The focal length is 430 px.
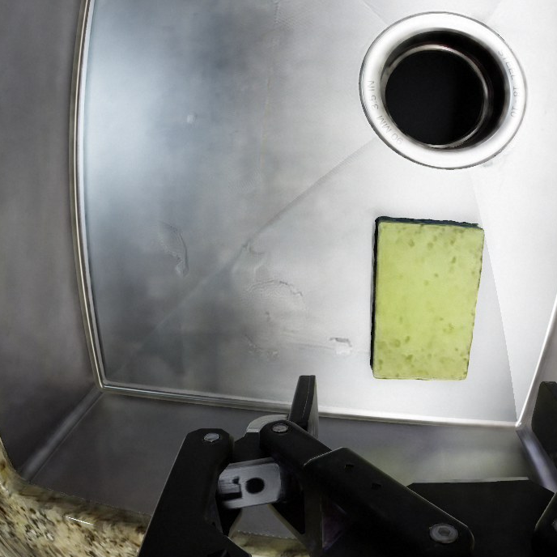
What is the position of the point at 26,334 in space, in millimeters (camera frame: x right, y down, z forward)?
(-184, 31, 276)

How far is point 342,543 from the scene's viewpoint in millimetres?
71

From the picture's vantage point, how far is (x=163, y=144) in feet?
1.00

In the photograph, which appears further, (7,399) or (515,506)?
(7,399)

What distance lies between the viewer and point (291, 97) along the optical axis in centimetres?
28.3

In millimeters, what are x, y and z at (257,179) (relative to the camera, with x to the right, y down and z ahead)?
(-16, -70, 302)

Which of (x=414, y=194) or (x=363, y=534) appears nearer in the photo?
(x=363, y=534)

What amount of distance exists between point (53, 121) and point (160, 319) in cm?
18.1

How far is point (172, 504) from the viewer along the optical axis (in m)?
0.08

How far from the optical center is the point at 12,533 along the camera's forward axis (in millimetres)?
252

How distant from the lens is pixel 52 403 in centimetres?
30.3

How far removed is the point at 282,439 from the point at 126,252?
266 mm

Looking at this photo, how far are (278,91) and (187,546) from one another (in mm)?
279

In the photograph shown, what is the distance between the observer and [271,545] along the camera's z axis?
0.21 metres

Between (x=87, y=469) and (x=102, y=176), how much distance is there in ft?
0.71

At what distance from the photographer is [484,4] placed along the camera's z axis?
0.24 meters

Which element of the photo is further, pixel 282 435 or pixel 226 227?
pixel 226 227
